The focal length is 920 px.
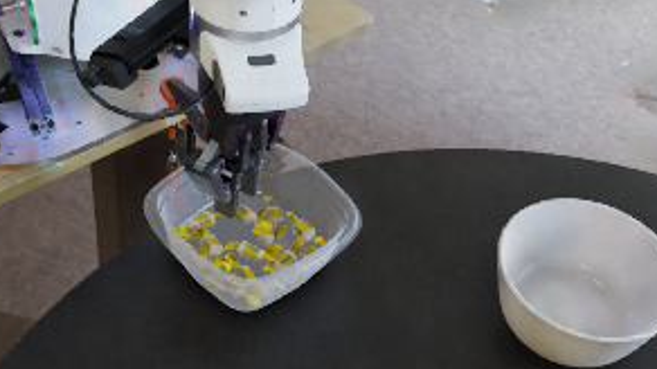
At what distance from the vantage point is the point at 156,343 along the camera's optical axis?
78.9cm

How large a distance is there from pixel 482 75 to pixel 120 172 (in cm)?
141.9

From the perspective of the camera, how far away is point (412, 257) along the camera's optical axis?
34.96 inches

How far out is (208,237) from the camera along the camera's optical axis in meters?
0.857

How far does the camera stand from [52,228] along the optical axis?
183.2 cm

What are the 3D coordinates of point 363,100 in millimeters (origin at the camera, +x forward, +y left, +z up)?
(2209, -84, 203)

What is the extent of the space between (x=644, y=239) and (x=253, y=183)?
36.5 cm

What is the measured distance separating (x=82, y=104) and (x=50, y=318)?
28.3 centimetres

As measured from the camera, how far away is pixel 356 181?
0.954 m

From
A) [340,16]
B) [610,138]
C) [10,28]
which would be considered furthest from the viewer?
[610,138]

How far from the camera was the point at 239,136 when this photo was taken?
0.785 meters

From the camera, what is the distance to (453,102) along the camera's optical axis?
2236 millimetres

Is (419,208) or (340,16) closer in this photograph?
(419,208)

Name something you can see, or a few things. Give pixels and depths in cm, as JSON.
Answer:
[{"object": "bowl", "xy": [579, 316], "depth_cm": 84.7}, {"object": "lunchbox", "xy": [169, 196], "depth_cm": 85.0}]

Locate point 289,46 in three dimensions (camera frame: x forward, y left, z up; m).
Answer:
(0.697, 0.030, 0.105)

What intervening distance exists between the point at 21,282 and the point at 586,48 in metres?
1.559

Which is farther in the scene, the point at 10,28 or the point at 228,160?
the point at 10,28

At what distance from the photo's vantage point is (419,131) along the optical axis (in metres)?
2.148
